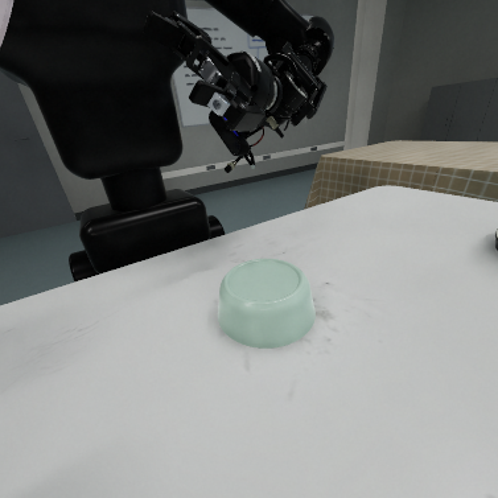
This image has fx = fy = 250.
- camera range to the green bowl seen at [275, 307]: 9 inches
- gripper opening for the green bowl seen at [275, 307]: 4 inches
